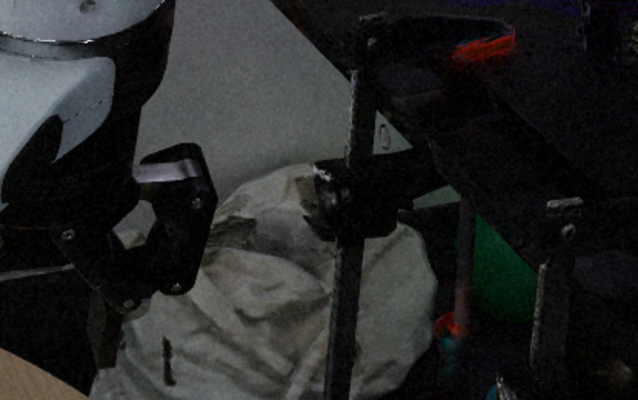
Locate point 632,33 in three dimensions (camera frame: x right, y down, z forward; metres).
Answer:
(0.165, -0.088, 1.378)

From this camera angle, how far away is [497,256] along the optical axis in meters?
2.86

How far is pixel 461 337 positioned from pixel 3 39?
662 millimetres

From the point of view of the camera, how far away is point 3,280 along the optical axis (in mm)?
2769

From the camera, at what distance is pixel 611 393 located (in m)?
1.23

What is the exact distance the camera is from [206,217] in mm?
975

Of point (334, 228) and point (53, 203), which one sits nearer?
point (53, 203)

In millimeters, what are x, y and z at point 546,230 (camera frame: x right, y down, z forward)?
(102, 13, 1174)

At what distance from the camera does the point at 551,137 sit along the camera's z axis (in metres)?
1.30

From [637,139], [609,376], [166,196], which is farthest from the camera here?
[637,139]

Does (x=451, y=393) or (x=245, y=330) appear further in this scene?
(x=245, y=330)

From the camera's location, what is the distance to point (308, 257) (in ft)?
9.20

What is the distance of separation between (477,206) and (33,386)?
301 mm

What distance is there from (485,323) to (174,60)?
0.48 m

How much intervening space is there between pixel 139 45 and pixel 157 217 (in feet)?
0.40

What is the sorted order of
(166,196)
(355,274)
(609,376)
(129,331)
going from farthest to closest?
(129,331) → (355,274) → (609,376) → (166,196)

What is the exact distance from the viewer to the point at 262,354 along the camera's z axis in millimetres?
2705

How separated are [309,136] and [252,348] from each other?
269 mm

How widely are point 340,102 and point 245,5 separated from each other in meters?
0.18

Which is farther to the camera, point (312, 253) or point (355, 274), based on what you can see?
point (312, 253)

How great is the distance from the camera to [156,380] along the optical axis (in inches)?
105.14

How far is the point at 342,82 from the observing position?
111.25 inches

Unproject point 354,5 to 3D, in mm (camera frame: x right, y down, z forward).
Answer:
(20, -108, 1454)
